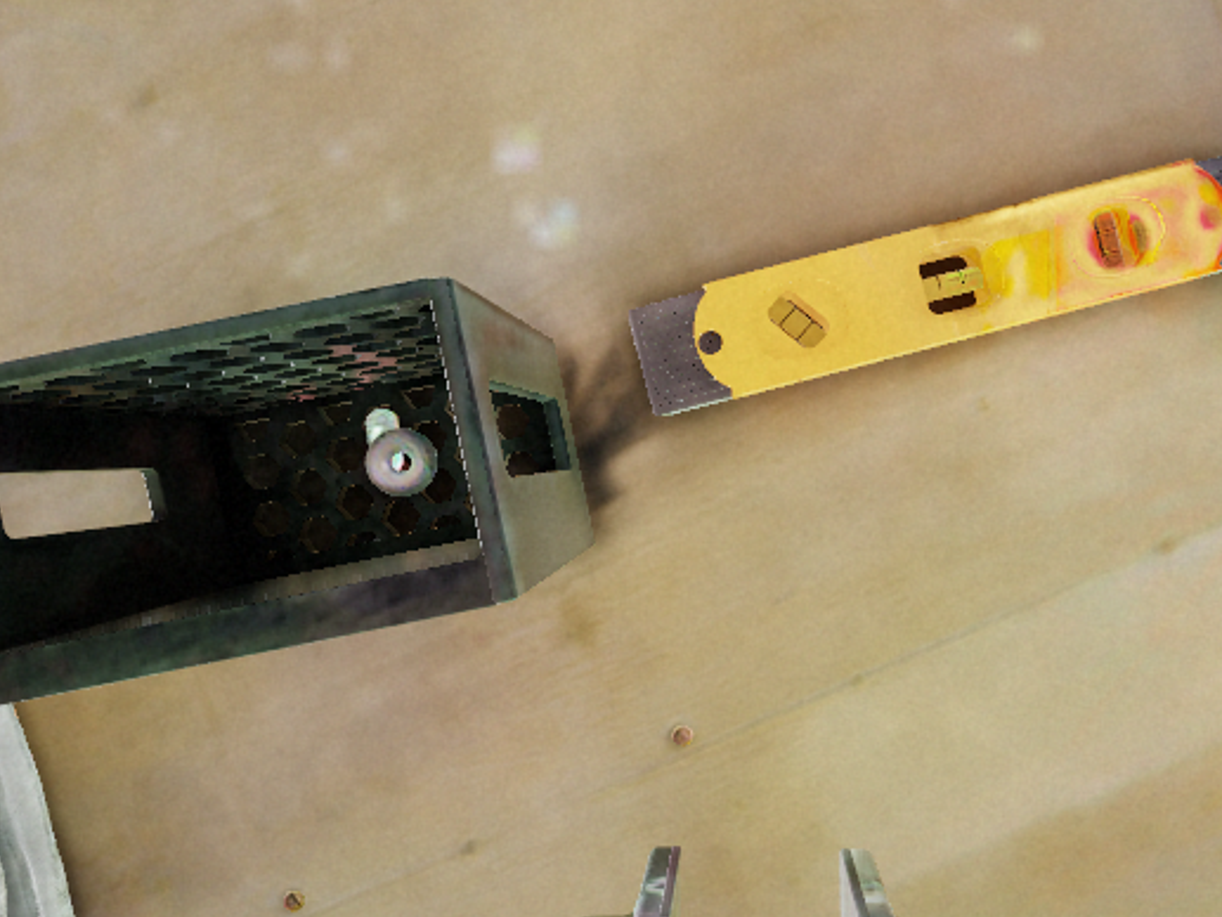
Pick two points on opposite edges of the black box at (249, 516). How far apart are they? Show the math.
True size ~ 7.8 cm
Endpoints: (211, 321), (276, 649)
Size in the image = sqrt((276 - 211)**2 + (649 - 321)**2) = 334 px
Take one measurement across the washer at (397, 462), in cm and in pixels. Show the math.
True size ~ 2.4 cm
Endpoints: (366, 462), (437, 462)
Size in the image = 437 - 366 = 71 px
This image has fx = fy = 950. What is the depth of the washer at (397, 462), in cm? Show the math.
Distance = focal length * true size / size in the image = 950 * 2.4 / 71 = 32.1 cm
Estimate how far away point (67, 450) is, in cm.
27.2
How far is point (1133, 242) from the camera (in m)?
0.339
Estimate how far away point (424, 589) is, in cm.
22.2
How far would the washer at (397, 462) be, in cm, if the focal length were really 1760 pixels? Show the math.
Distance = focal length * true size / size in the image = 1760 * 2.4 / 71 = 59.5 cm
